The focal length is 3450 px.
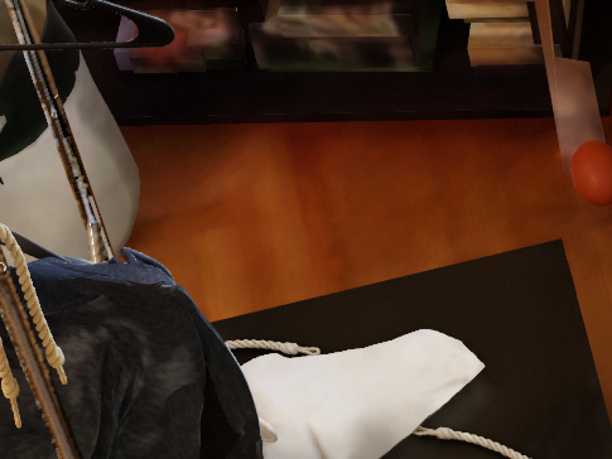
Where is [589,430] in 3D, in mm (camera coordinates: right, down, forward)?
(365, 259, 4433)

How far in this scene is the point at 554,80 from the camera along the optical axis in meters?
5.231

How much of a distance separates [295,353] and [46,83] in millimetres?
695

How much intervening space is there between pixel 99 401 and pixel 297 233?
1876mm

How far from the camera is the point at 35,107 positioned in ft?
16.727

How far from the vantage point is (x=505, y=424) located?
4.464m

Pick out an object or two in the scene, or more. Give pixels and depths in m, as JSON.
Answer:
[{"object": "cord", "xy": [447, 434], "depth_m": 4.454}, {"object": "rope", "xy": [29, 295], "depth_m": 3.277}, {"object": "black hanger", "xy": [162, 29], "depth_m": 3.651}]

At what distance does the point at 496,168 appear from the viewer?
5351 mm

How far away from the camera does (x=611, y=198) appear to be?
17.104ft

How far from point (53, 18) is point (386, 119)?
2.002 ft

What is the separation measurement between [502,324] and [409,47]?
0.954 meters

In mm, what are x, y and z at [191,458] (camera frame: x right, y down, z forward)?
(-116, 232, 3500)

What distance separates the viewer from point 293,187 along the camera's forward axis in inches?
212.74

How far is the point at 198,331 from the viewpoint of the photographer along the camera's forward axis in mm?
3437

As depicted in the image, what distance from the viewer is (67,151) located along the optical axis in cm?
415.5
